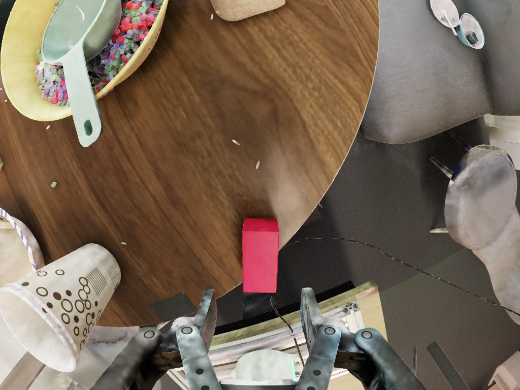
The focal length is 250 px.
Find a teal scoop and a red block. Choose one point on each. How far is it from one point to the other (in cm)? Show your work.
Teal scoop: pixel (99, 21), depth ≈ 12.2 cm
Red block: pixel (263, 238), depth ≈ 19.6 cm
Difference in the image plane ≈ 19.2 cm
Depth difference = 19.6 - 12.2 = 7.4 cm
Total distance = sqrt(difference in the image plane^2 + depth difference^2) = sqrt(19.2^2 + 7.4^2) = 20.6 cm
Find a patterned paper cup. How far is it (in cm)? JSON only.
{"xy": [76, 303], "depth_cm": 15.2}
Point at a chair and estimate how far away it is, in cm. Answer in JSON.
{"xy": [491, 225], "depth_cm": 87.3}
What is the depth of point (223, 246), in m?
0.230
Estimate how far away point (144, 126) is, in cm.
20.2
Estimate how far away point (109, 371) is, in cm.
7.6
